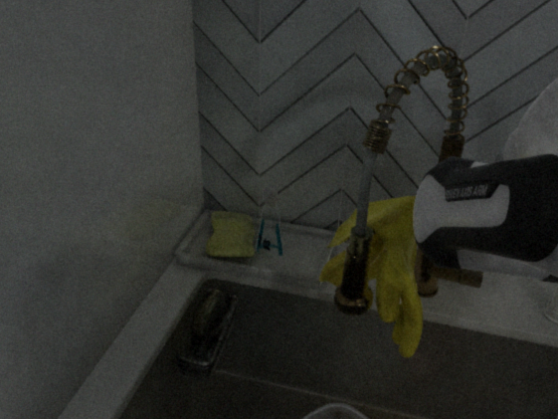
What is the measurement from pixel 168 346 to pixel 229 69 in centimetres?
44.0

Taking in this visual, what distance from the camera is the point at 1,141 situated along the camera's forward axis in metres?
0.515

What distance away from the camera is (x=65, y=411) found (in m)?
0.690

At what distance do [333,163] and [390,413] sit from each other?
1.464 ft

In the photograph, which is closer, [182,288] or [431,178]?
[431,178]

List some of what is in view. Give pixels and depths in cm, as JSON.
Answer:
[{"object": "faucet", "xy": [355, 289], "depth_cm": 68.6}, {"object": "sink caddy", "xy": [202, 370], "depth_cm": 84.7}, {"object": "yellow rubber gloves", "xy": [398, 258], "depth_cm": 67.5}, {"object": "yellow sponge", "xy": [240, 231], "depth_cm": 96.5}]

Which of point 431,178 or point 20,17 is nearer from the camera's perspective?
point 431,178

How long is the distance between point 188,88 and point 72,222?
338 millimetres

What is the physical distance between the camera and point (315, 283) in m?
0.880

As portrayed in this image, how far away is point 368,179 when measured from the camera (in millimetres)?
610

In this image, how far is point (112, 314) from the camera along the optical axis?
30.45 inches

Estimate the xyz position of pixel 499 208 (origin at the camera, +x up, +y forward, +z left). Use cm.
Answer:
(0.1, 33.0, -13.2)

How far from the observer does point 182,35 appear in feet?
2.759

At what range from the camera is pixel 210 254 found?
0.916 metres

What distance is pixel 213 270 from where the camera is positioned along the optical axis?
3.040 ft

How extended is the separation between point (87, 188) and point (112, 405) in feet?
0.891

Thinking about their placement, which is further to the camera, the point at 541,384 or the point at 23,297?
the point at 541,384

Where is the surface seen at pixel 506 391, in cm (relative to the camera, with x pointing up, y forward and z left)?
(-29.2, 88.4, -36.6)
